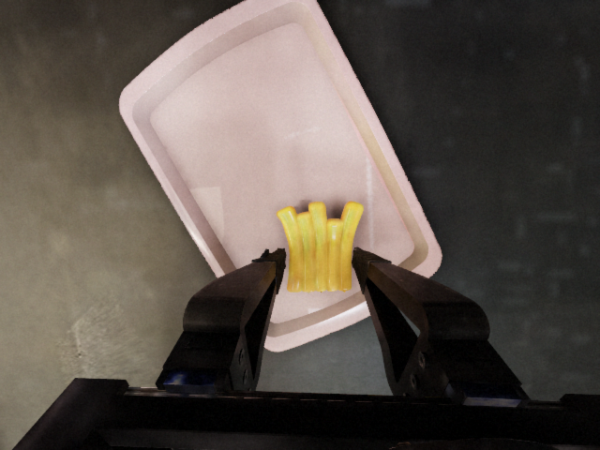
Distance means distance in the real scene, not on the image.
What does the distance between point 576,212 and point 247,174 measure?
9.35 inches

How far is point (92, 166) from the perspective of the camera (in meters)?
0.163

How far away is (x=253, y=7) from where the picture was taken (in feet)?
0.451

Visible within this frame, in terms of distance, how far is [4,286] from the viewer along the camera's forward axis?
0.577 feet

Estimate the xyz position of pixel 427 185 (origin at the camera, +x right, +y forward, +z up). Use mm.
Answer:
(92, 158, 29)

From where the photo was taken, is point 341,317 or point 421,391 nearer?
point 421,391

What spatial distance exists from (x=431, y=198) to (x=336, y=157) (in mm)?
75

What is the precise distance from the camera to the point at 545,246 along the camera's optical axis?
0.160 m

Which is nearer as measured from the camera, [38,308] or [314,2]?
[314,2]

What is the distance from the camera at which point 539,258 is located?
161mm

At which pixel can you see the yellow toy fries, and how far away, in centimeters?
(309, 231), 14.0 centimeters

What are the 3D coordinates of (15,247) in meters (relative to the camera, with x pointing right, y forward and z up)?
(-0.224, 0.172, -0.018)

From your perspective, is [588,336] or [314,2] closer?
[314,2]

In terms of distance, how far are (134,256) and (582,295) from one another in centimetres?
34.1

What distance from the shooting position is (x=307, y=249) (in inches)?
5.55

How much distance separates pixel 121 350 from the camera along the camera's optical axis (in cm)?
17.9

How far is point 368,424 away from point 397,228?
0.128 meters

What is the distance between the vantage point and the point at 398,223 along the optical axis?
15.9 cm
